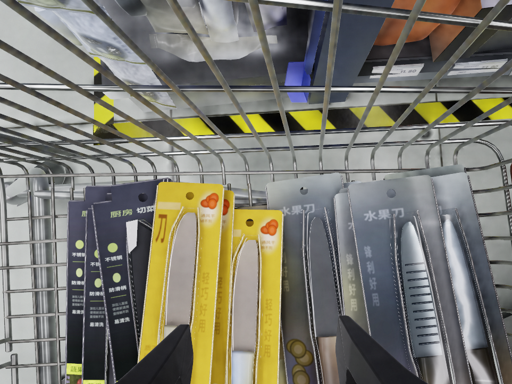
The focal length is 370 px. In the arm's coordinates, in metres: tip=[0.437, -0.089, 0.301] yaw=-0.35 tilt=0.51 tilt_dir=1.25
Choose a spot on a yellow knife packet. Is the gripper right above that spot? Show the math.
Yellow knife packet: pixel (260, 244)
Going straight down, the gripper lands at: (271, 267)
Gap right in the image ≈ -0.011 m
Gap up in the image ≈ 0.022 m
Image right, in the arm's axes = (cos(yaw), sin(yaw)) = (cos(-0.35), sin(-0.35)) = (0.939, -0.343)
Image up, in the arm's axes = (-sin(yaw), cos(yaw)) = (0.343, 0.939)
Move = gap right × image right + gap up × image up = -0.011 × (0.939, -0.343) + 0.022 × (0.343, 0.939) = (-0.003, 0.024) m
Target = tip + move = (0.437, -0.089) + (-0.003, 0.024) = (0.434, -0.065) m
Length of the move = √((-0.003)² + 0.024²) = 0.024 m
Lined up (within 0.02 m)? 0.024 ≥ 0.02, so no
